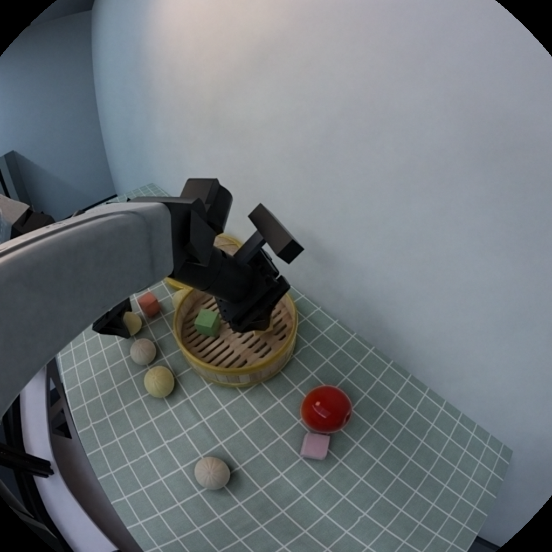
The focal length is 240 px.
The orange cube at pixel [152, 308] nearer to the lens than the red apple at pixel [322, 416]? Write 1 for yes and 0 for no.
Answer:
0
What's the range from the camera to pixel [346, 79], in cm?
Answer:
23.4
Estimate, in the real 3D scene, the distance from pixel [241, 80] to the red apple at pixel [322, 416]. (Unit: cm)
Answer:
57.7
